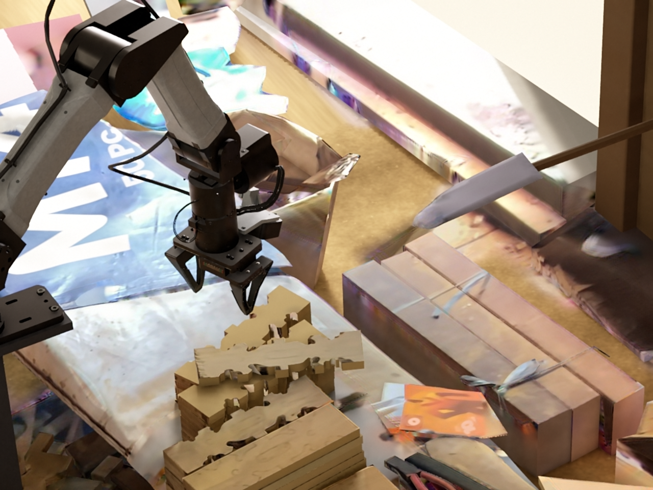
From the spot at [267, 184], how far is the notched strip located at [320, 353]? No need to be exact.
roughly 0.6 m

I want to know how far the spot at [249, 245] is from the uncut wooden strip located at [255, 469]. No need to be exact.
roughly 0.3 m

The orange card located at [465, 411] — depth? No need to be exact.
roughly 3.2 m

Distance between the notched wooden block located at [202, 406] and the orange card located at [465, 411] please
No need to be exact.
roughly 0.4 m

camera distance: the spot at [267, 184] less than the notched wooden block located at [202, 406]? Return a boolean.
false

distance from the spot at [375, 319] to the spot at [636, 382]? No need to be exact.
roughly 0.4 m

